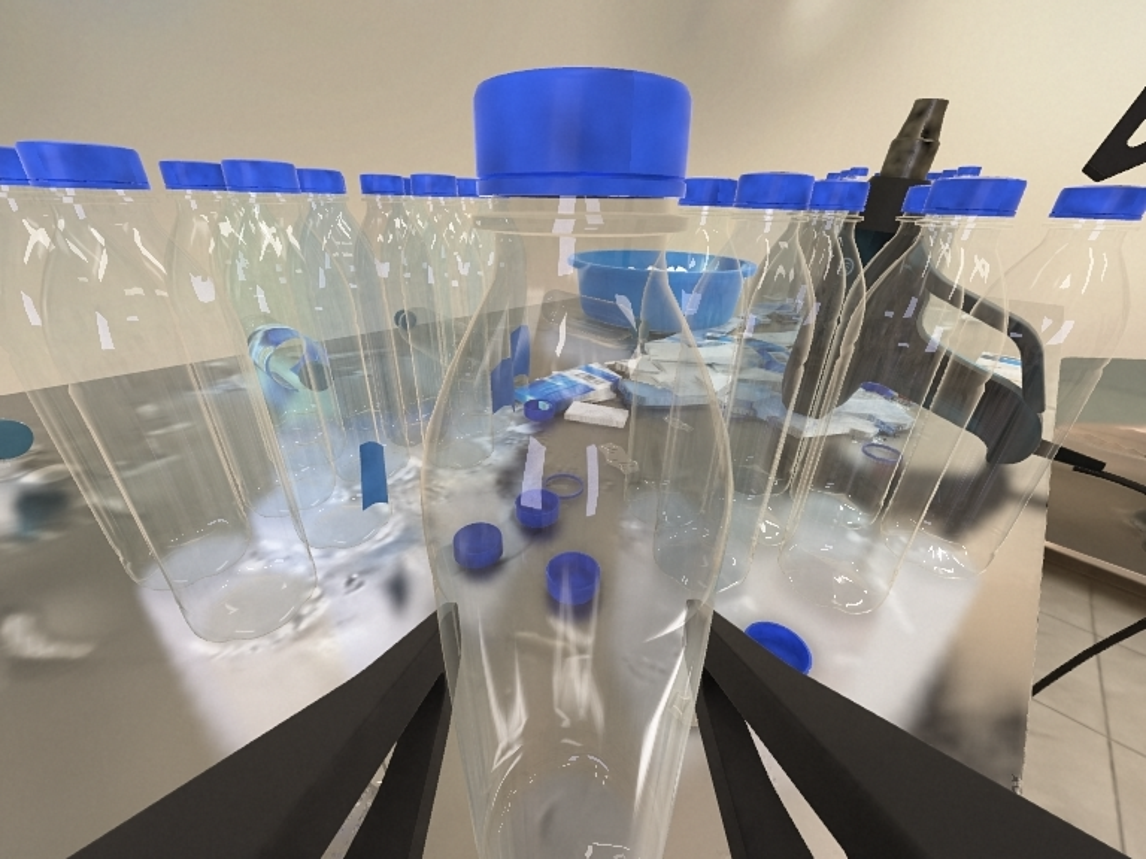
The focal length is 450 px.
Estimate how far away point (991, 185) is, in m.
0.160
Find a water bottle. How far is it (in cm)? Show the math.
Position in the image: (843, 522)
Edge pixels: (804, 599), (981, 216)
Size in pixels = √((981 - 804)² + (599 - 216)²) = 422 px
Actual size ≈ 18.5 cm
Distance = focal length · actual size / size in pixels = 450 · 18.5 / 422 = 19.7 cm
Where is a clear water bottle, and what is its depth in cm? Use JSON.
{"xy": [606, 464], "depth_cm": 5.7}
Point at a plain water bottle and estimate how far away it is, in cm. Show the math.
Position in the image: (191, 394)
Edge pixels: (46, 140), (287, 623)
Size in pixels = √((287 - 46)² + (623 - 140)²) = 540 px
Actual size ≈ 19.7 cm
Distance = focal length · actual size / size in pixels = 450 · 19.7 / 540 = 16.4 cm
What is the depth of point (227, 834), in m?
0.042
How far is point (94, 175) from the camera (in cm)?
14.0
